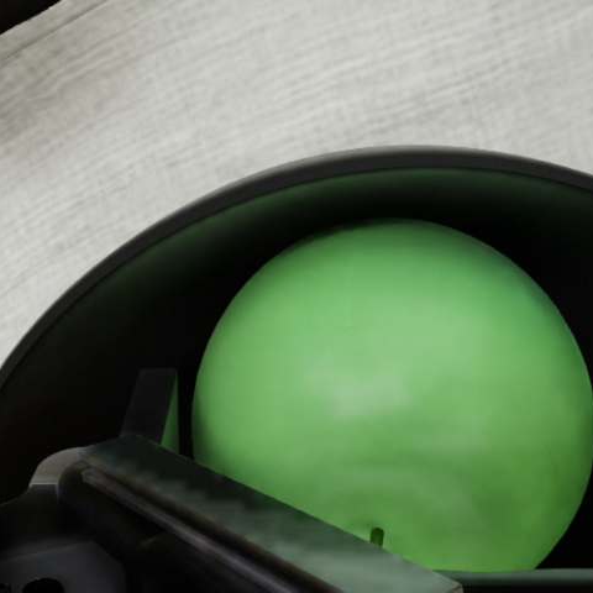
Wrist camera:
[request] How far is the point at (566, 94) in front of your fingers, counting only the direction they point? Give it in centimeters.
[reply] About 6.5 cm.
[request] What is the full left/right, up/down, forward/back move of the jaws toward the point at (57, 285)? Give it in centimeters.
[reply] Looks like 8.3 cm left, 0.1 cm up and 6.8 cm forward.
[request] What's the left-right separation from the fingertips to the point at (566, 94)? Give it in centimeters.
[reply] 5.6 cm right or so.
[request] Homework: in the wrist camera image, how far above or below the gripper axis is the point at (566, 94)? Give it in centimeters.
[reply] That's 5.5 cm up, gripper frame.
